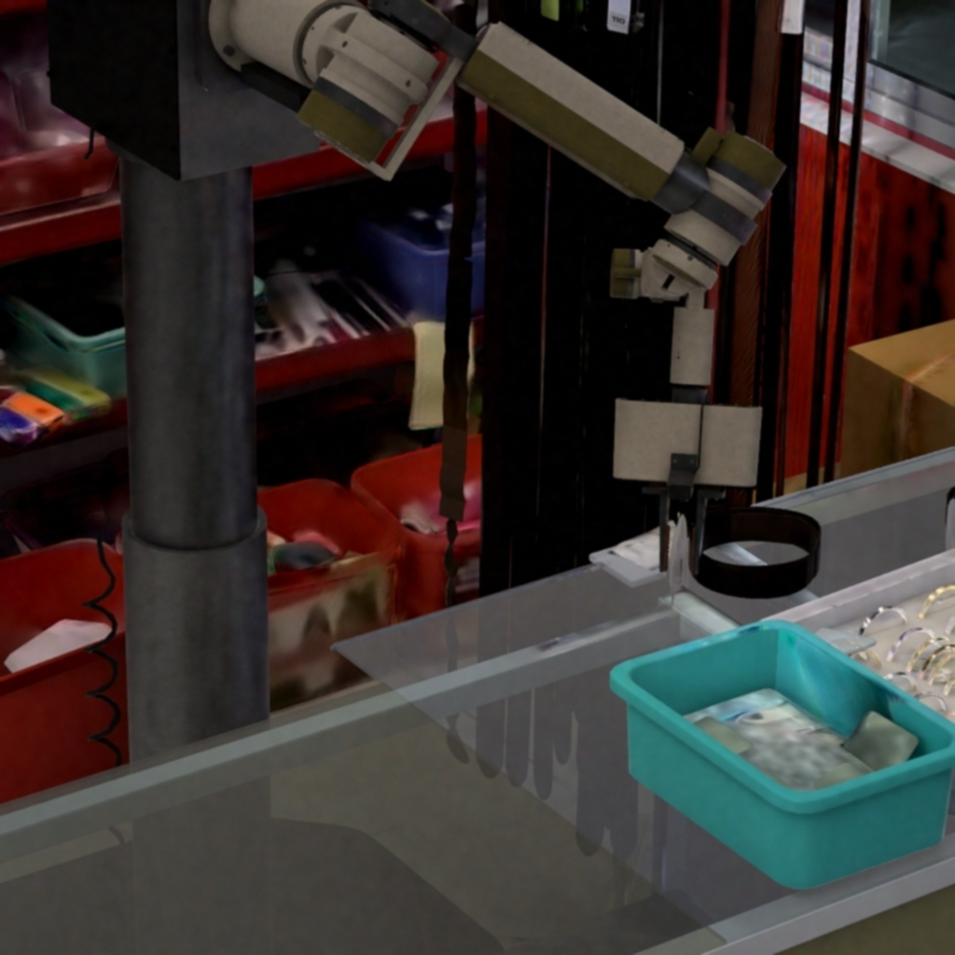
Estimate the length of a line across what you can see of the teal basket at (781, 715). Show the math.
Actual size ≈ 33.3 cm
Edges: (638, 657), (932, 845)
Size in pixels = sqrt((932 - 638)^2 + (845 - 657)^2) = 349 px
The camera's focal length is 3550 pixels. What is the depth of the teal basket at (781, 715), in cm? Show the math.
Depth = focal length * actual size / size in pixels = 3550 * 33.3 / 349 = 338.7 cm
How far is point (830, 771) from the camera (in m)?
3.304
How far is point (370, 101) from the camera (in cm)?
324.9
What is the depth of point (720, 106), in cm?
411.8
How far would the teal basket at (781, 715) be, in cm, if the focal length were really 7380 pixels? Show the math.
Depth = focal length * actual size / size in pixels = 7380 * 33.3 / 349 = 704.2 cm
